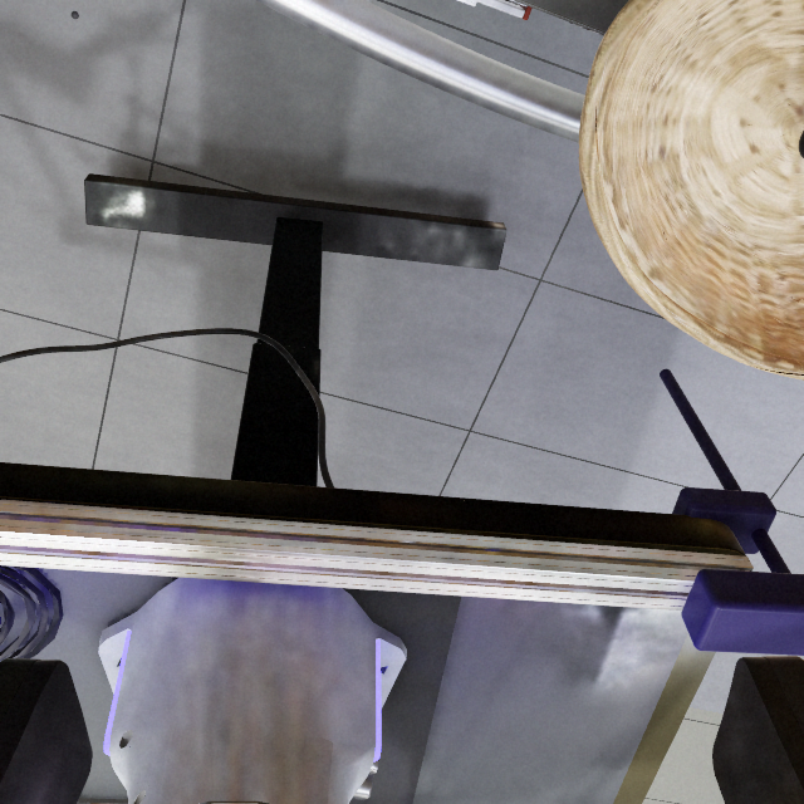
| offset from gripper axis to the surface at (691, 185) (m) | right 0.127, then down 0.016 |
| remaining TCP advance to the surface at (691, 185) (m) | 0.282 |
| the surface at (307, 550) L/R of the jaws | left |
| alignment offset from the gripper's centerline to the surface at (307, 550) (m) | left 0.051, then down 0.214 |
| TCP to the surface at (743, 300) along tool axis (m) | 0.260 |
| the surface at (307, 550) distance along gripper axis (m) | 0.276 |
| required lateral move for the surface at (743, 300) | right |
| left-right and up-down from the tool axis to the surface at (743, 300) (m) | right 0.150, then down 0.060 |
